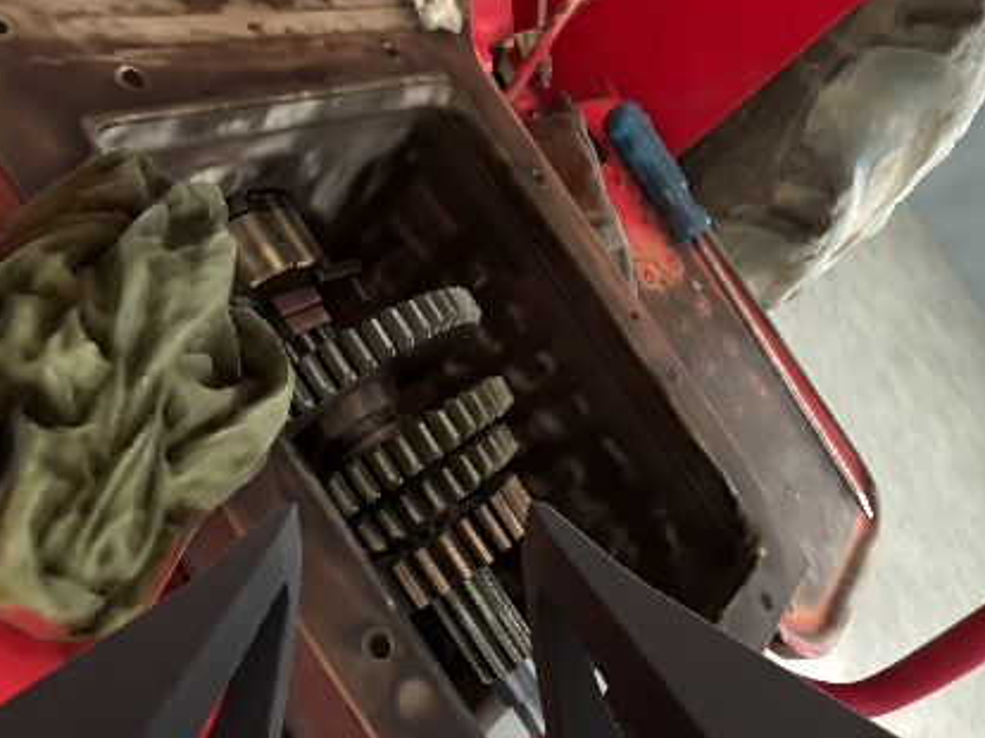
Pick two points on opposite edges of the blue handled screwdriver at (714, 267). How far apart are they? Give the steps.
Physical size ≈ 39.6 cm
Endpoints: (613, 107), (870, 515)
Size in the image = √((870 − 613)² + (515 − 107)²) = 482 px
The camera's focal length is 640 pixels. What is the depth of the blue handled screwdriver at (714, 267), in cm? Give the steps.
Depth = focal length × physical size / size in the image = 640 × 39.6 / 482 = 52.6 cm
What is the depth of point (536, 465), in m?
0.45
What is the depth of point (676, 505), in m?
0.39
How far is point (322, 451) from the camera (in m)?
0.36
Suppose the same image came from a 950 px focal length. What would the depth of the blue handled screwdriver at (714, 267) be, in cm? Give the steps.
Depth = focal length × physical size / size in the image = 950 × 39.6 / 482 = 78.0 cm
